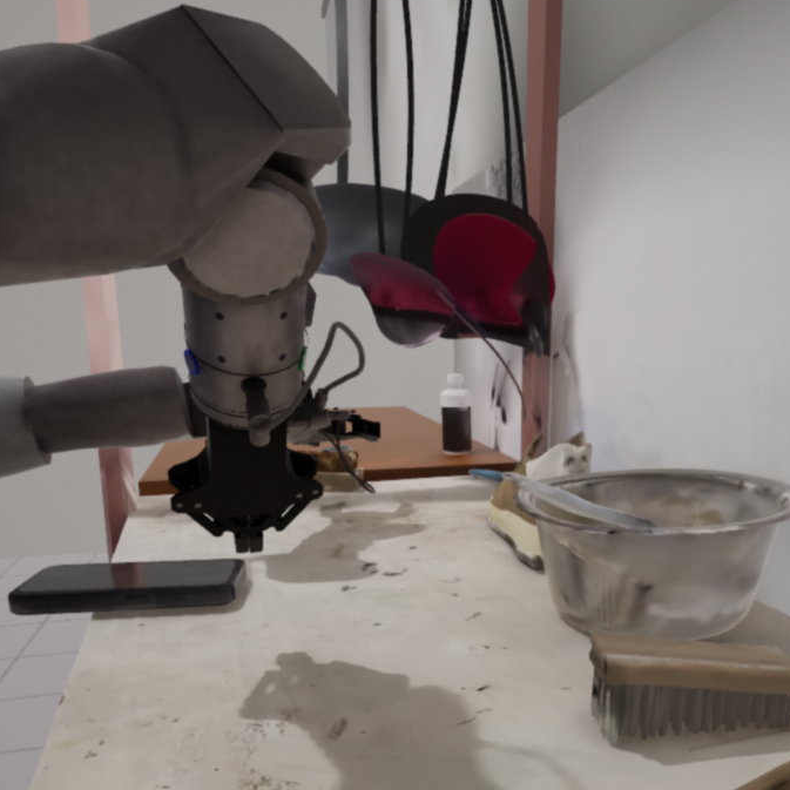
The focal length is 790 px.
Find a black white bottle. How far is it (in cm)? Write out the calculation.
Position in the image: (452, 444)
Opposite edges: (456, 374), (456, 453)
Span in the image = 453 - 374 = 79 px
True span ≈ 13.0 cm
Distance = focal length × true span / span in the image = 790 × 13.0 / 79 = 130.0 cm
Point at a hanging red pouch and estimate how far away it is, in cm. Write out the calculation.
Position in the image: (480, 279)
Opposite edges: (471, 314), (492, 214)
Span in the image = √((492 - 471)² + (314 - 214)²) = 102 px
True span ≈ 12.6 cm
Distance = focal length × true span / span in the image = 790 × 12.6 / 102 = 97.6 cm
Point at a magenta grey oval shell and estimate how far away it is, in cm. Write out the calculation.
Position in the image: (411, 301)
Opposite edges: (389, 255), (428, 342)
Span in the image = √((428 - 389)² + (342 - 255)²) = 95 px
True span ≈ 11.4 cm
Distance = focal length × true span / span in the image = 790 × 11.4 / 95 = 94.8 cm
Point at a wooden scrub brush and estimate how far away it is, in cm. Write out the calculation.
Position in the image: (734, 677)
Opposite edges: (690, 729), (697, 640)
Span in the image = √((697 - 690)² + (729 - 640)²) = 89 px
True span ≈ 4.9 cm
Distance = focal length × true span / span in the image = 790 × 4.9 / 89 = 43.5 cm
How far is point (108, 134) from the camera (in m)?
0.231
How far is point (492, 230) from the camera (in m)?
0.992
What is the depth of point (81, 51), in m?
0.239
